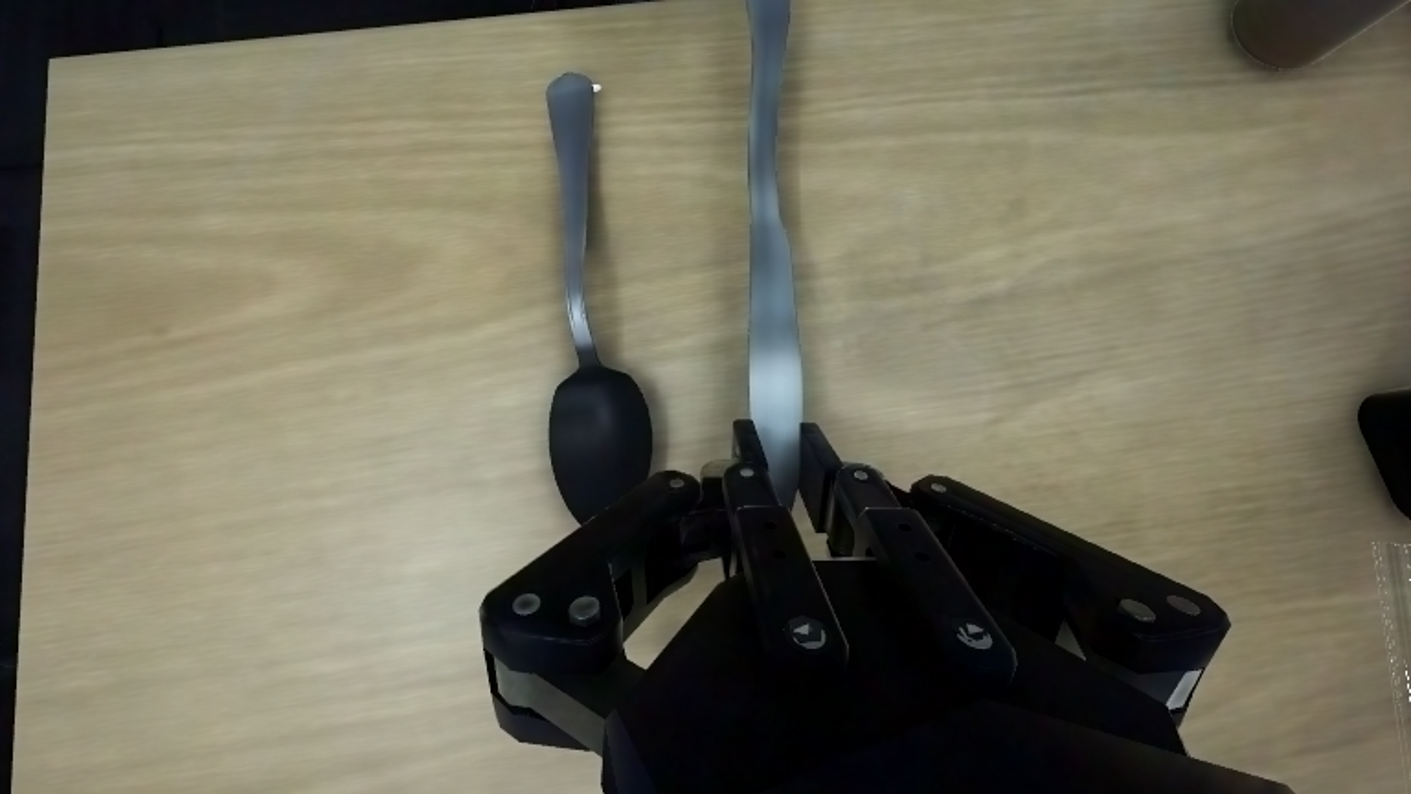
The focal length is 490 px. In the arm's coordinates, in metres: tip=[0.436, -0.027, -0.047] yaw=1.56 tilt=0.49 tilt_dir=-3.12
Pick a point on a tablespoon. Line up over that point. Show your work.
Tablespoon: at (585, 464)
Going straight down, the gripper lands at: (762, 447)
Gap right in the picture ≈ -0.071 m
Gap up in the picture ≈ -0.008 m
Picture right, in the arm's axes = (cos(yaw), sin(yaw)) = (cos(1.56), sin(1.56)) = (0.011, 1.000)
Picture up, in the arm's axes = (-sin(yaw), cos(yaw)) = (-1.000, 0.011)
Move = gap right × picture right + gap up × picture up = -0.071 × (0.011, 1.000) + (-0.008) × (-1.000, 0.011) = (0.007, -0.071) m
Target = tip + move = (0.436, -0.027) + (0.007, -0.071) = (0.443, -0.098) m
Distance to move = √(0.007² + (-0.071)²) = 0.071 m
Lined up before moving (within 0.02 m)? 0.071 ≥ 0.02, so no
